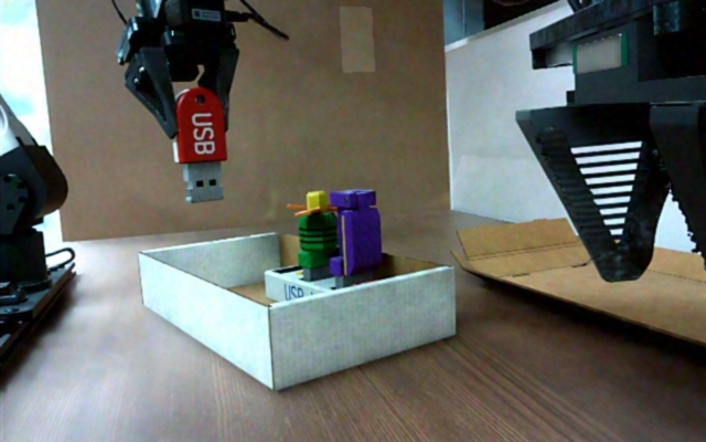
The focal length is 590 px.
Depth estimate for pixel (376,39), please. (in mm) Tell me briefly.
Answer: 1291 millimetres or so.
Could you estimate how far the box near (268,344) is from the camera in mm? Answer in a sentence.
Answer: The camera is 398 millimetres from the box near (268,344).
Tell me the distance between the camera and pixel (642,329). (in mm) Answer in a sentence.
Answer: I'd estimate 452 millimetres.
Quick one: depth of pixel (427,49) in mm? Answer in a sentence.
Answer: Its depth is about 1327 millimetres.
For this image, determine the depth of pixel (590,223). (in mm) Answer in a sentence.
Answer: Its depth is about 241 millimetres.
